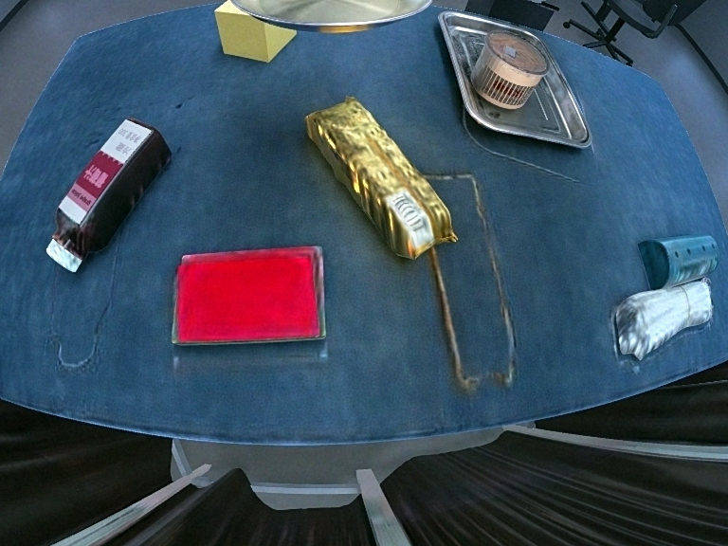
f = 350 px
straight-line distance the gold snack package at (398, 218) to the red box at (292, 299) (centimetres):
10.1
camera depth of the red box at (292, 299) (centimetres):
25.9
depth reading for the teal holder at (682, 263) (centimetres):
29.0
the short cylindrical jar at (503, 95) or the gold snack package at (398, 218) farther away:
short cylindrical jar
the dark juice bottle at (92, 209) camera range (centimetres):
22.8
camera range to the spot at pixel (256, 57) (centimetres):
35.0
